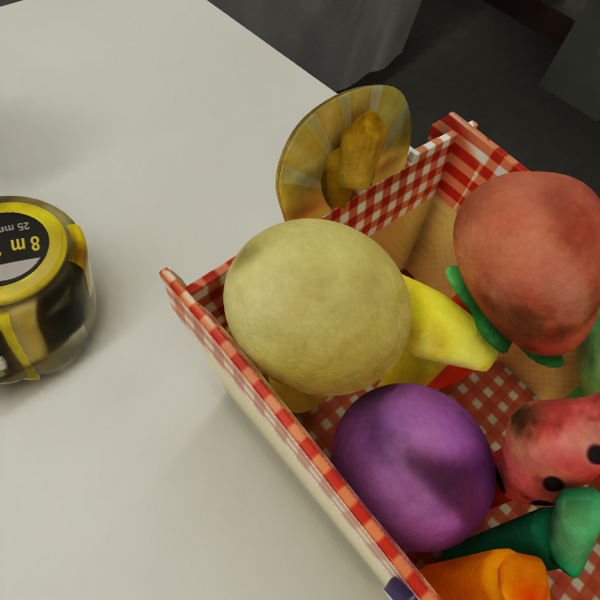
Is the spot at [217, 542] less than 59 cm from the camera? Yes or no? Yes.
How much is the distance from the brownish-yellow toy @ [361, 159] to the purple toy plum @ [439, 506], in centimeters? Looks like 12.3 cm.
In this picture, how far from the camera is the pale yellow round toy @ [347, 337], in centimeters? Around 16.1 cm.
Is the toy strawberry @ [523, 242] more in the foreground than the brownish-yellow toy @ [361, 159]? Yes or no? Yes.
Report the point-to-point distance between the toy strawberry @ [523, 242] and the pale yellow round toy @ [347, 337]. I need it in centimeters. It comes to 6.6 cm.
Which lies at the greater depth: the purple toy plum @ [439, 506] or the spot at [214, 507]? The spot at [214, 507] is deeper.
